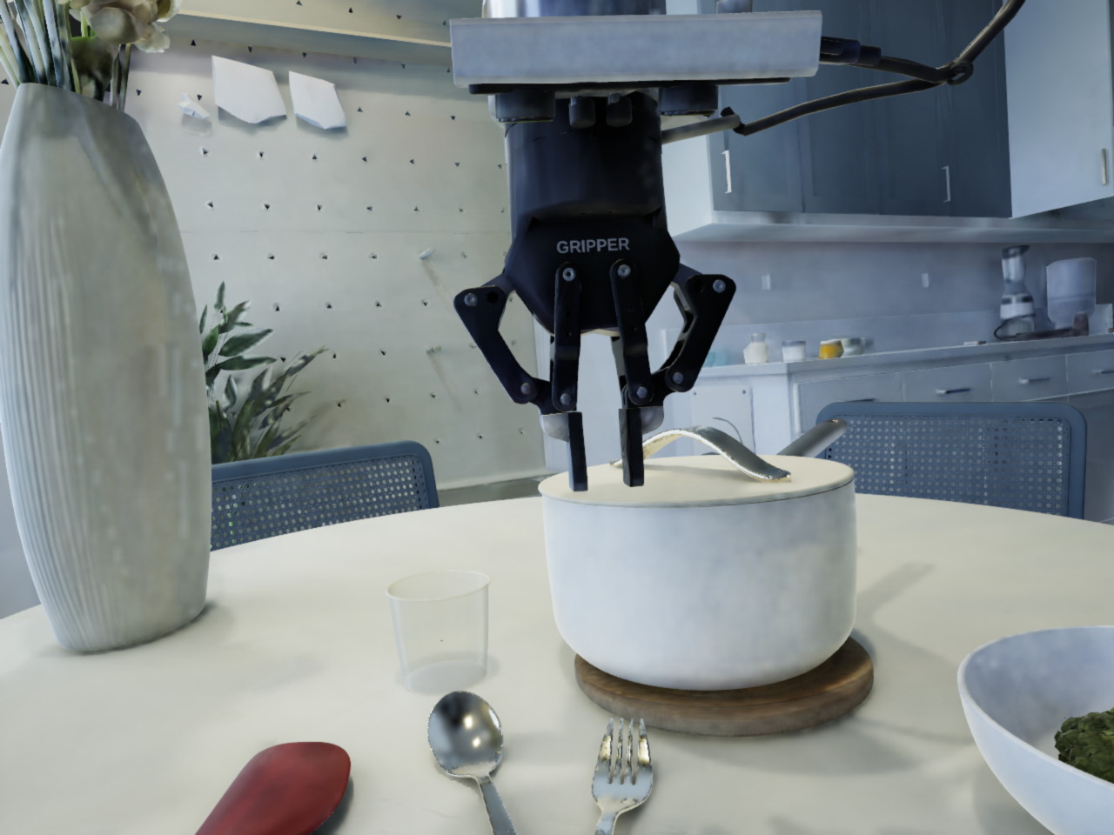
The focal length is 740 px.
Along its longest axis, the white pot measures 18 centimeters.
